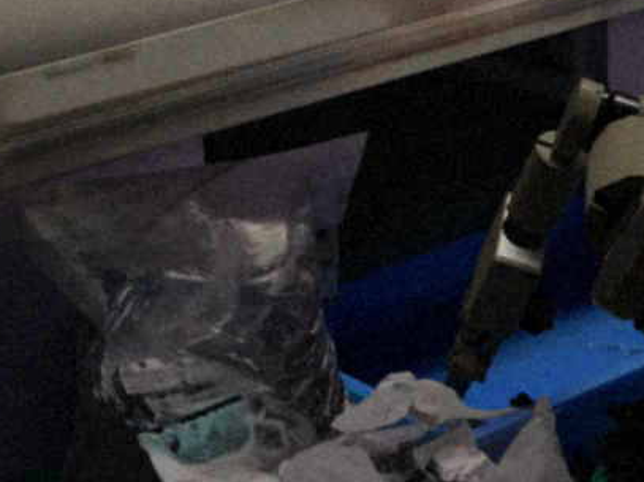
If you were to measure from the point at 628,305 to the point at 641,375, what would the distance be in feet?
1.58

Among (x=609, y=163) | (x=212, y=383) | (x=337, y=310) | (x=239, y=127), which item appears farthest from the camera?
(x=239, y=127)

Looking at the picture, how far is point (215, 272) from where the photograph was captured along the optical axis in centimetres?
154.0

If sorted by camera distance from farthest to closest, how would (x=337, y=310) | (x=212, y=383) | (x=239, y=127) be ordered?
1. (x=239, y=127)
2. (x=337, y=310)
3. (x=212, y=383)

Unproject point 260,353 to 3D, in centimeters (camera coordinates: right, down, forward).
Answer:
(-4.8, 8.7, 152.6)

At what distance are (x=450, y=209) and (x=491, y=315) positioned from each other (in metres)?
0.34

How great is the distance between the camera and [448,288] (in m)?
2.02

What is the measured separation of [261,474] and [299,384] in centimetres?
8.1

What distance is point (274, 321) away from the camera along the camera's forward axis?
154.1cm

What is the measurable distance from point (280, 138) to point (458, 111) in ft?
0.66

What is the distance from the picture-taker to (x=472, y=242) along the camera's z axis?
6.668 feet

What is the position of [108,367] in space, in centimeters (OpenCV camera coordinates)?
(-16.4, 9.7, 151.5)

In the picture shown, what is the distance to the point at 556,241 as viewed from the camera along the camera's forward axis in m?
2.11

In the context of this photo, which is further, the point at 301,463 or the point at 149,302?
the point at 149,302

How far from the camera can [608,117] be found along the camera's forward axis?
1439 millimetres

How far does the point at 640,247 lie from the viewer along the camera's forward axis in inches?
47.00

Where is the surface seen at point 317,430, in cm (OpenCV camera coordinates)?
(-0.4, 15.0, 154.8)

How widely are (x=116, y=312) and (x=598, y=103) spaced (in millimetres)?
402

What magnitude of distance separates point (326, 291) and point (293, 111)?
41.9cm

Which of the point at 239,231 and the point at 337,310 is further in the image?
the point at 337,310

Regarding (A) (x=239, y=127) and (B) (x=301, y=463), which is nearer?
(B) (x=301, y=463)

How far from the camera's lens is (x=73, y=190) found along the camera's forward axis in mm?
1515

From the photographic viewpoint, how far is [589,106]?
4.702ft
